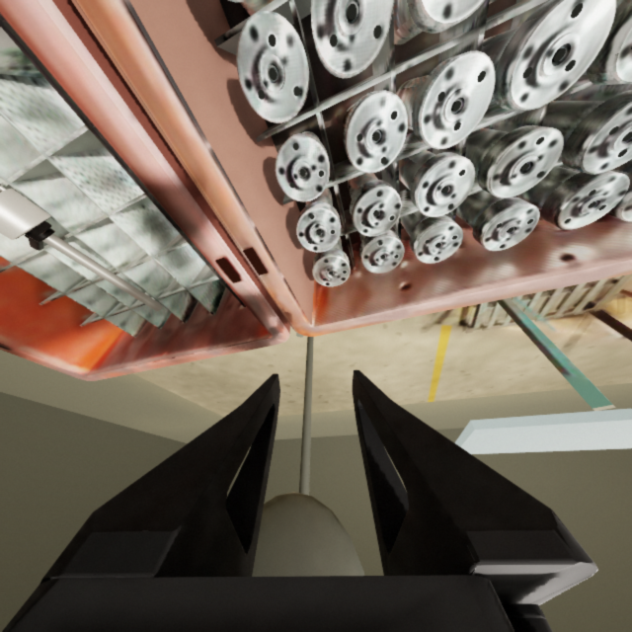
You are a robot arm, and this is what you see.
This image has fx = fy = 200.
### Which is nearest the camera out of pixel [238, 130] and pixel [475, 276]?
Comparing how far pixel [238, 130] and pixel [475, 276] are from the camera, the nearer is pixel [238, 130].

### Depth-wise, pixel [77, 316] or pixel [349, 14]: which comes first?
Between pixel [77, 316] and pixel [349, 14], the one that comes first in depth is pixel [349, 14].

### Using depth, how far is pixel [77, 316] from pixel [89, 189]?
The real-world distance between pixel [77, 316] and pixel [89, 189] is approximately 8.6 inches.

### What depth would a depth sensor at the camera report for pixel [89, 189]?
Looking through the camera, pixel [89, 189] is about 6.4 inches away.

